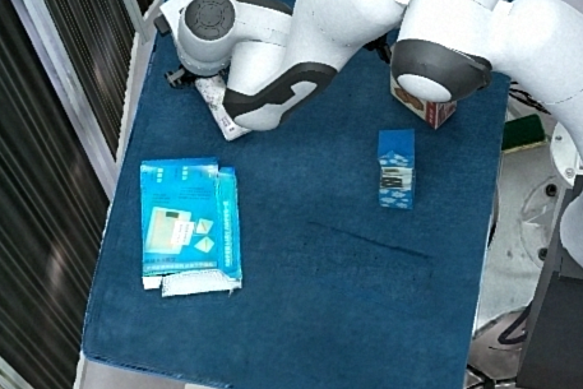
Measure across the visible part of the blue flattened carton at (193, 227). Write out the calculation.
Real size ≈ 15.5 cm
Opposite edges: (143, 229), (238, 226)
Apparent size = √((238 - 143)² + (229 - 226)²) = 95 px
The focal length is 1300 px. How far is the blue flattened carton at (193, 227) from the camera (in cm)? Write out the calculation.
Depth = focal length × real size / apparent size = 1300 × 15.5 / 95 = 212.1 cm
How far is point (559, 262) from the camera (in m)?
2.009
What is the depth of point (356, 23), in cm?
157.2
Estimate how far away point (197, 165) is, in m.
2.121
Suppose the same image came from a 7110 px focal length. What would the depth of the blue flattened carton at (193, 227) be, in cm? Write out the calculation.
Depth = focal length × real size / apparent size = 7110 × 15.5 / 95 = 1160.1 cm
